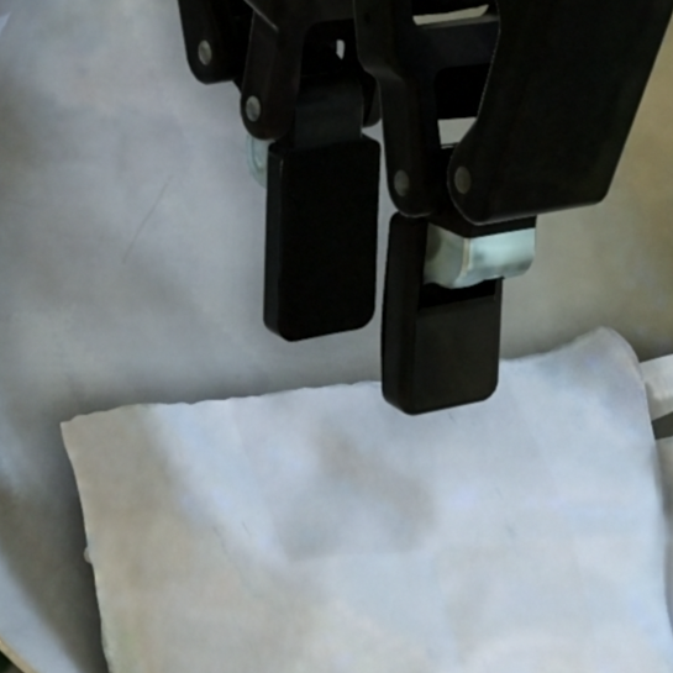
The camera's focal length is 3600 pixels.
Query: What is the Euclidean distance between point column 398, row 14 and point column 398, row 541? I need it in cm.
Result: 11 cm
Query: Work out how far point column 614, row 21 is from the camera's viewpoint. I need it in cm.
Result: 60 cm
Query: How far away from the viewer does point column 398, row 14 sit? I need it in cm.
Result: 62 cm
